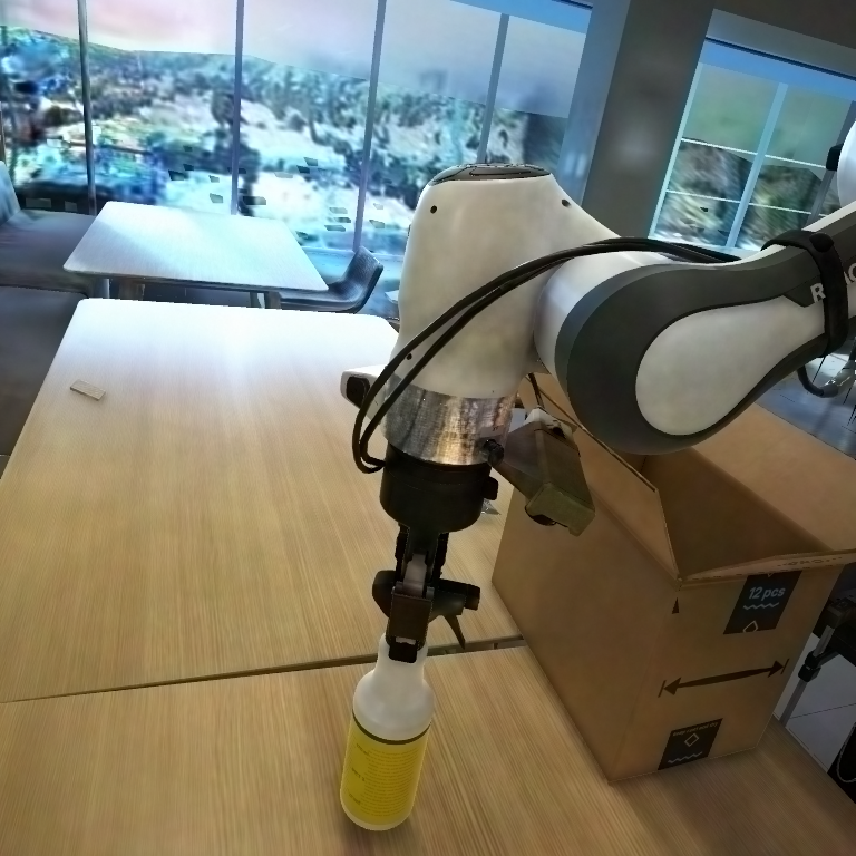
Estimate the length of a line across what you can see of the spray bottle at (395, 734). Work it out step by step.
Real span ≈ 6.5 cm
Opposite edges: (350, 726), (426, 740)
Apparent span = sqrt((426 - 350)^2 + (740 - 726)^2) = 77 px
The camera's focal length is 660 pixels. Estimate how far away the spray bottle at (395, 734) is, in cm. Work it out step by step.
Depth = focal length * real span / apparent span = 660 * 6.5 / 77 = 55.7 cm
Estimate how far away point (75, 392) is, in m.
1.335
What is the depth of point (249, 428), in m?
1.311
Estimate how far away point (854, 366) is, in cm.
49.8
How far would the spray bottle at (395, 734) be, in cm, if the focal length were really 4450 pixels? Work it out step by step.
Depth = focal length * real span / apparent span = 4450 * 6.5 / 77 = 375.6 cm
